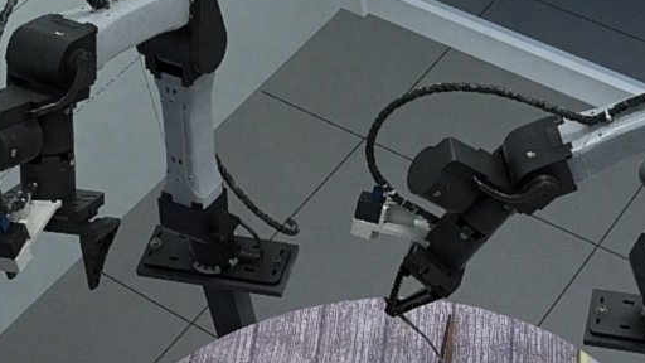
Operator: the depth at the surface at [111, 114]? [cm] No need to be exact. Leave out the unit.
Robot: 287
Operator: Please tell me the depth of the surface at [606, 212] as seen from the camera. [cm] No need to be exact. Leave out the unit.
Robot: 289
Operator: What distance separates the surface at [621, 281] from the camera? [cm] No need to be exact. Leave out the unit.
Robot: 276
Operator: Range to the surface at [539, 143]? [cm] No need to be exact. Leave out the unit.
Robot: 147
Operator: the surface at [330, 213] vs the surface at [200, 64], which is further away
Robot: surface at [330, 213]
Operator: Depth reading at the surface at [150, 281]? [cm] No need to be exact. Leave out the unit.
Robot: 291
